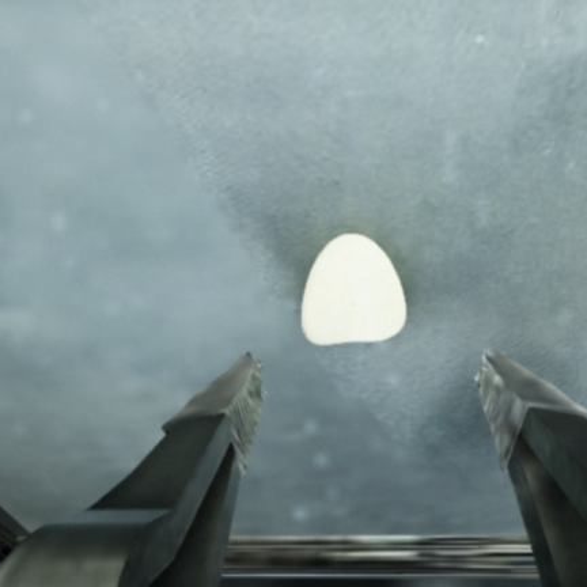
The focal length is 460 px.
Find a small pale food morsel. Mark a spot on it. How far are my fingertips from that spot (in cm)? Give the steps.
Where the fingertips would meet: at (369, 366), depth ≈ 13.9 cm
Small pale food morsel: at (347, 303), depth ≈ 16.3 cm
Ahead = object depth − fingertip depth = 16.3 − 13.9 = 2.4 cm
Right of the fingertips ≈ -0.7 cm
Down from the fingertips ≈ -1.8 cm
Straight-line distance = √(ahead² + right² + down²) = √(2.4² + (-0.7)² + (-1.8)²) = 3.1 cm
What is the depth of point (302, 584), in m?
0.32
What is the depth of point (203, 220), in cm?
15.0
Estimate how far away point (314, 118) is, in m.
0.13
